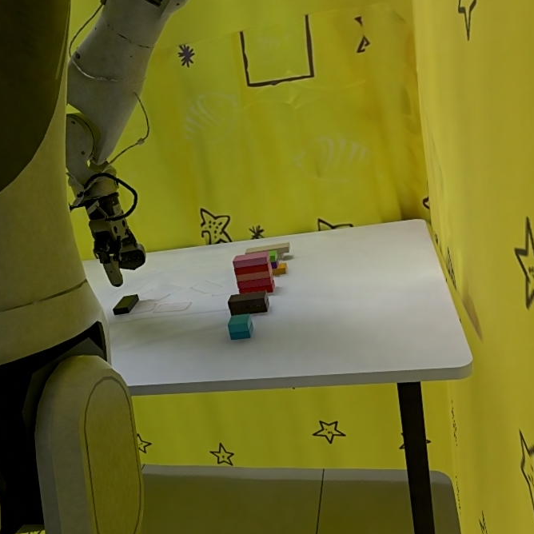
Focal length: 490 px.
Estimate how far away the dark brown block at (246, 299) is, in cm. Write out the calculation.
True span: about 6.3 cm
Endpoints: (228, 302), (267, 297)
Apparent span = sqrt((267 - 228)^2 + (302 - 297)^2) = 39 px
Depth = focal length * true span / apparent span = 490 * 6.3 / 39 = 79.2 cm
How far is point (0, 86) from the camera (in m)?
0.37
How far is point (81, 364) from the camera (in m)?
0.45
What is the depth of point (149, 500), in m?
1.49
